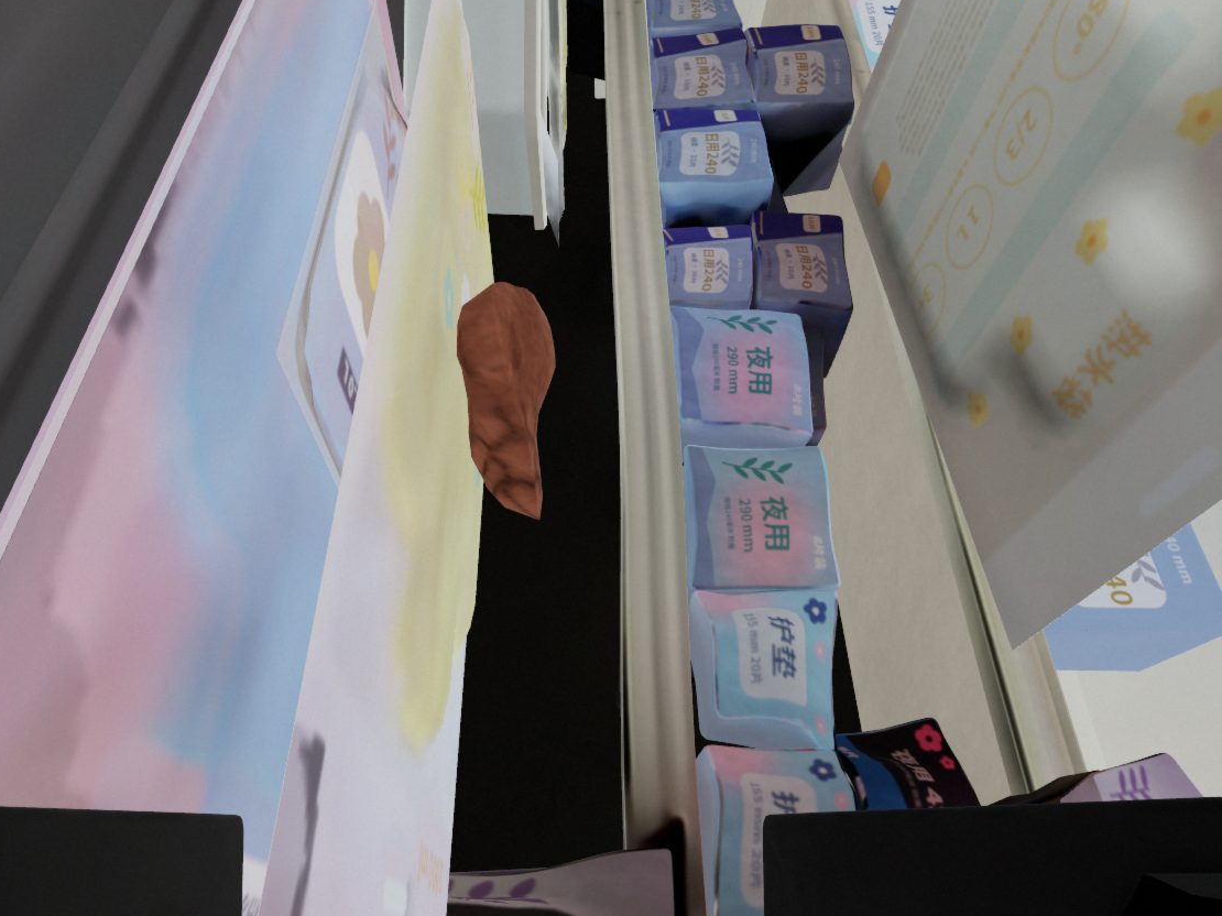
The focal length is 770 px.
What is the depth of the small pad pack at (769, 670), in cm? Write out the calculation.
Physical size ≈ 9.9 cm
Endpoints: (692, 670), (832, 670)
Apparent size = 832 - 692 = 140 px
Distance = focal length · physical size / apparent size = 770 · 9.9 / 140 = 54.5 cm
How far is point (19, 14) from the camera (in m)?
0.217
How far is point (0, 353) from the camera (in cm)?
15.4
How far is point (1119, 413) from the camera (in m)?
0.247
